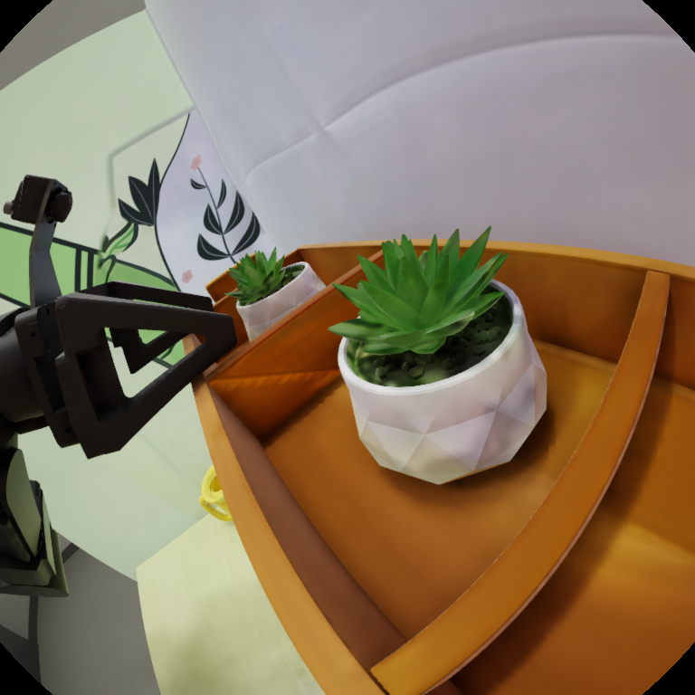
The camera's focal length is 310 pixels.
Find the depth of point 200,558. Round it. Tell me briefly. Roughly 48 centimetres from the viewpoint.
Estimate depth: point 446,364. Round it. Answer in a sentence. It's about 7 centimetres away.
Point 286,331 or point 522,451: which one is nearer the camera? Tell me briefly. Going with point 522,451.
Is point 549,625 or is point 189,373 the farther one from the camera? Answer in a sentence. Point 189,373 is the farther one.
